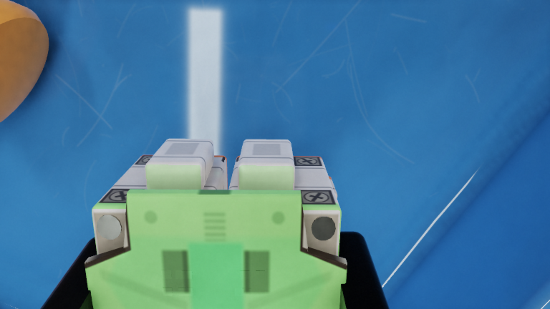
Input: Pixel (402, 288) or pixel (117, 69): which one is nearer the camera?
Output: Pixel (117, 69).
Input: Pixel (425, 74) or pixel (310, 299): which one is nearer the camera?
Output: Pixel (310, 299).
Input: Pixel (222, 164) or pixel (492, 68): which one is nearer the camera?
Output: Pixel (222, 164).
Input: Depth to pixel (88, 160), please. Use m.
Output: Roughly 0.126 m.
